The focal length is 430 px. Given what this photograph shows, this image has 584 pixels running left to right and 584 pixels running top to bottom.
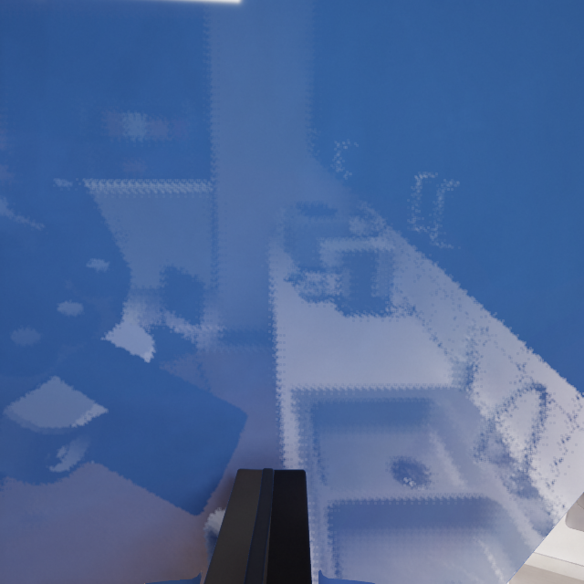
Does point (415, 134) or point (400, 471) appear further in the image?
point (400, 471)

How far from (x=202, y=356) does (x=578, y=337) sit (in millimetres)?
183

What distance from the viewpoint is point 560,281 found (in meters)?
0.153

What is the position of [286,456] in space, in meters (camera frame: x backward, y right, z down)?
(-0.089, -0.001, 0.034)

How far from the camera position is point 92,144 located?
49 mm

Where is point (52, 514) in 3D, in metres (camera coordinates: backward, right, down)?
(-0.060, -0.033, 0.031)

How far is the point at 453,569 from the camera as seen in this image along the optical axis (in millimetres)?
182

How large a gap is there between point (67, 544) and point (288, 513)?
33 millimetres

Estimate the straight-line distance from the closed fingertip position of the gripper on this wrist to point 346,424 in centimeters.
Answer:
2.8

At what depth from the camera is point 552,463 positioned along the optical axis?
0.231m

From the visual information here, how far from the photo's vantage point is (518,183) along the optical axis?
112 millimetres

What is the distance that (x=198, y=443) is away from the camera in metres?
0.073

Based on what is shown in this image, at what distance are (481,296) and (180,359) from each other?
8.8cm

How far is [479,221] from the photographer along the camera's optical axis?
0.106 m

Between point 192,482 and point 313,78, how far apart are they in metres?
0.068

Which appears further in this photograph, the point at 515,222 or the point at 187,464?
the point at 515,222

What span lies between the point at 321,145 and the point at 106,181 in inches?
1.32

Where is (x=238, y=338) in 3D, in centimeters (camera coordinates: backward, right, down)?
(-7.1, -0.9, 0.8)

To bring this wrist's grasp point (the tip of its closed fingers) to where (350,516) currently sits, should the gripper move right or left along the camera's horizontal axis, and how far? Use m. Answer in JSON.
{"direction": "right", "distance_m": 0.019}

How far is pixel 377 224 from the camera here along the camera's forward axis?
0.273 feet

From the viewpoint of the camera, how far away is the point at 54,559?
6.3 cm

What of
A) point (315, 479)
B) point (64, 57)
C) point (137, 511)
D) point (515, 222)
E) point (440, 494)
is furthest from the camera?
point (440, 494)

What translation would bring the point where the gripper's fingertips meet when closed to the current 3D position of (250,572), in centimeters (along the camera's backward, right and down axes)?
(3.1, -0.1, -1.1)

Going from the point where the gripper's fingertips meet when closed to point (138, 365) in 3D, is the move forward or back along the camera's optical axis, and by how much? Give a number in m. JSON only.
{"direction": "back", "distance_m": 0.017}

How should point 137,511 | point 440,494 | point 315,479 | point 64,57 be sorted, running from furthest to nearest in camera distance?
point 440,494 > point 315,479 > point 137,511 > point 64,57

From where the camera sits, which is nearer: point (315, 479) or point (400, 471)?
point (315, 479)

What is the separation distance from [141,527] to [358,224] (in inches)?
2.50
